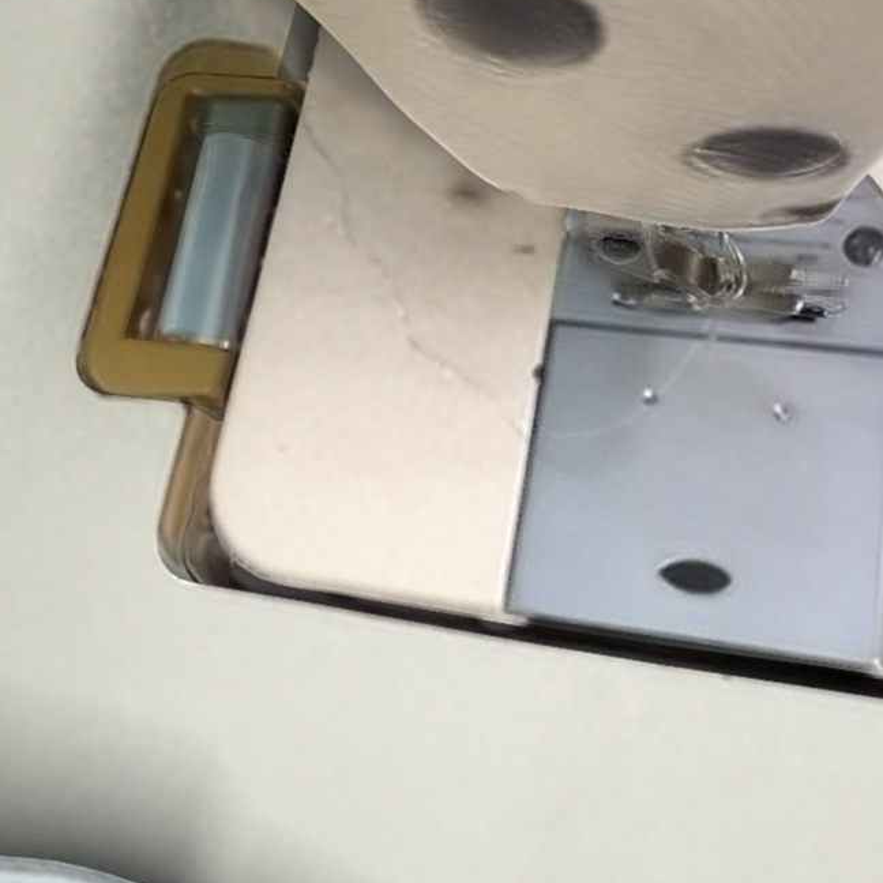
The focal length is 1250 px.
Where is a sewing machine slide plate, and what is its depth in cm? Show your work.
Position in the image: (645, 462)
Endpoints: (694, 642), (741, 338)
Size in pixels = √((741 - 694)² + (642 - 338)²) = 308 px
Real size ≈ 5.4 cm
Depth = focal length × real size / size in pixels = 1250 × 5.4 / 308 = 21.9 cm
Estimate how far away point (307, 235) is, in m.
0.246
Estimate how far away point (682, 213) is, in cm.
14.6
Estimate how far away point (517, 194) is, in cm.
15.1
